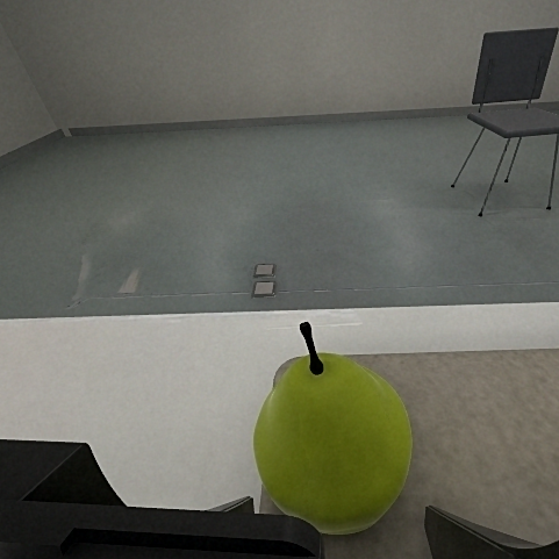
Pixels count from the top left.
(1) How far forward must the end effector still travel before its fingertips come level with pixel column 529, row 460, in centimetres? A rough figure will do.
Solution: 3 centimetres
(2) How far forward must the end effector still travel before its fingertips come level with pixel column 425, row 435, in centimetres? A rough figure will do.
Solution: 4 centimetres
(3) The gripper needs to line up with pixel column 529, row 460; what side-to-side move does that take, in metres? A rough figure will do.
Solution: 0.10 metres to the right
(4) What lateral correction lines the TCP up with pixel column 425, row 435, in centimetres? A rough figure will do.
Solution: 5 centimetres to the right
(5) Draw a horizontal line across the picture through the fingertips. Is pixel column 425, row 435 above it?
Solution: yes
